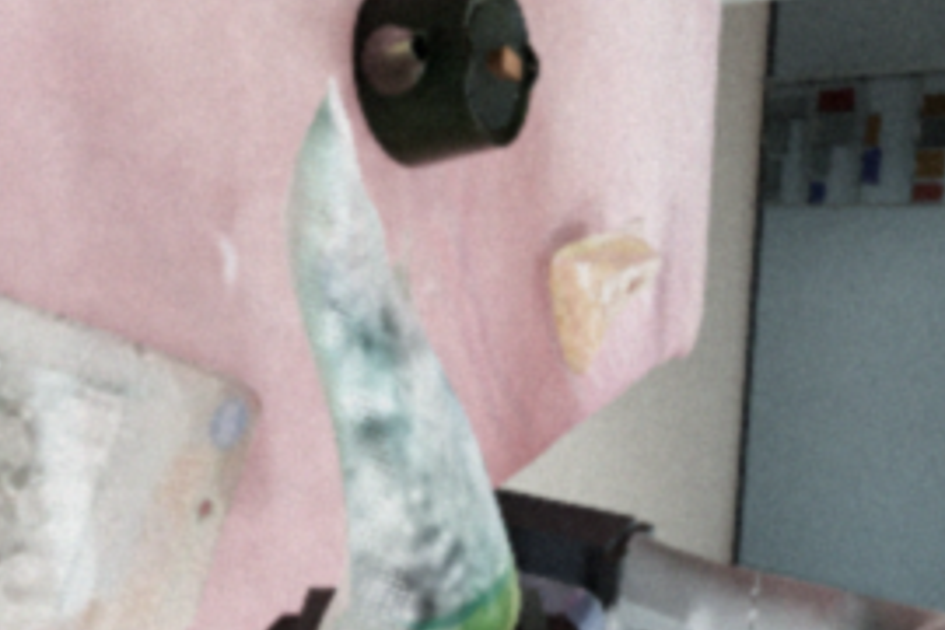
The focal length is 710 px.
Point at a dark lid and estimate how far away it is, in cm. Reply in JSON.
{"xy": [495, 47], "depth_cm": 35.5}
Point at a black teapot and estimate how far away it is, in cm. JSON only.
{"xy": [400, 106], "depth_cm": 33.9}
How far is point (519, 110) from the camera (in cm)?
38.3
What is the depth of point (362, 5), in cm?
34.0
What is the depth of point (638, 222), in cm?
64.0
